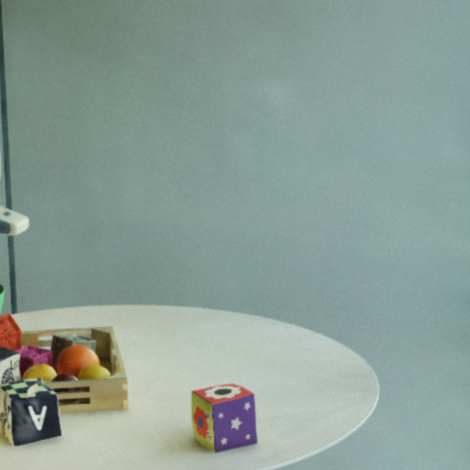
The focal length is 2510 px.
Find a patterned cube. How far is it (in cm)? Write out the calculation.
Location: (19, 407)
Endpoints: (24, 379), (32, 442)
Size in pixels = sqrt((32 - 24)**2 + (442 - 379)**2) = 64 px
Real size ~ 10.8 cm
Distance = focal length * real size / size in pixels = 2510 * 10.8 / 64 = 423.6 cm
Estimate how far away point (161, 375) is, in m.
4.313
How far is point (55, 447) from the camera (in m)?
4.007
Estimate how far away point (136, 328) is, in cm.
455.8
